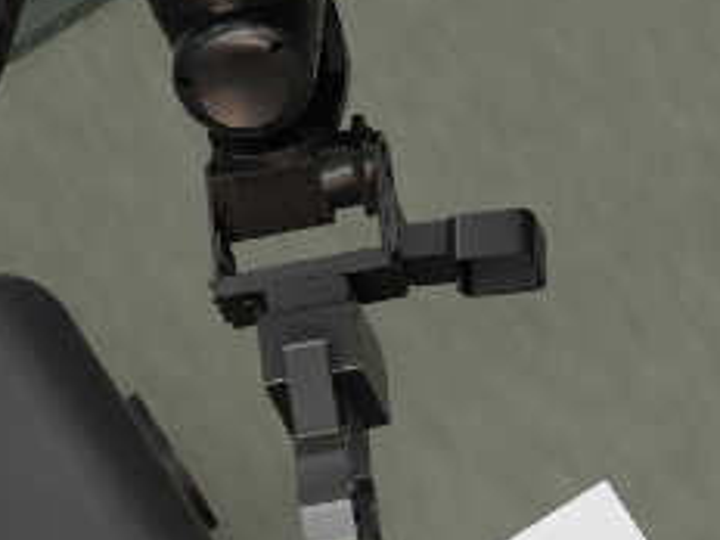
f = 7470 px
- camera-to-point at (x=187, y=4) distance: 3.9m
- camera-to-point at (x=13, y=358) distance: 4.5m
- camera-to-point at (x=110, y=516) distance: 4.4m
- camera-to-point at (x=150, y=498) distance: 4.4m
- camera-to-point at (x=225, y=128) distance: 3.9m
